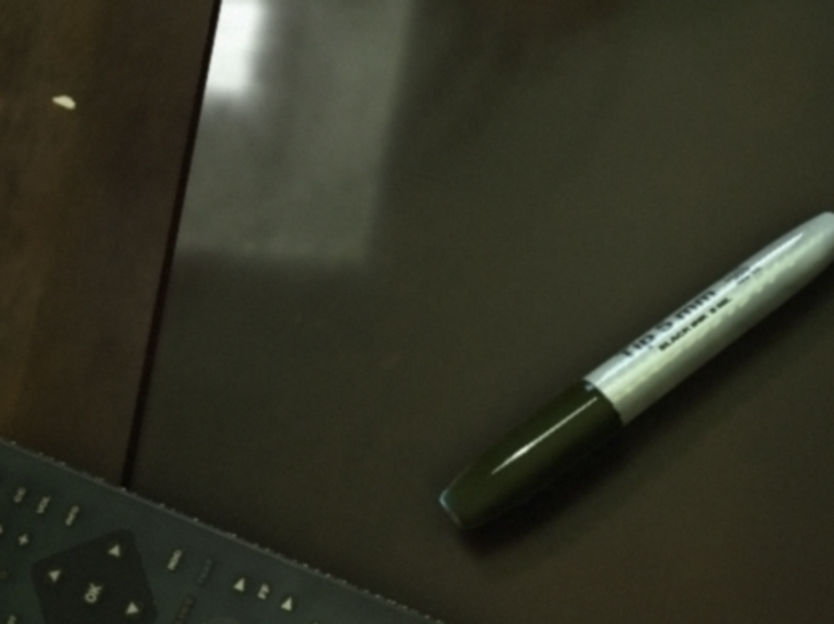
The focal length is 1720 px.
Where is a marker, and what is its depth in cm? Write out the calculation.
Location: (700, 318)
Edges: (706, 289), (740, 336)
Apparent span = sqrt((740 - 706)**2 + (336 - 289)**2) = 58 px
Actual span ~ 1.6 cm
Depth = focal length * actual span / apparent span = 1720 * 1.6 / 58 = 47.4 cm
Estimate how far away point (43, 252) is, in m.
0.516
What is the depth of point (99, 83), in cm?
53.6
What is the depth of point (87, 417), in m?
0.491
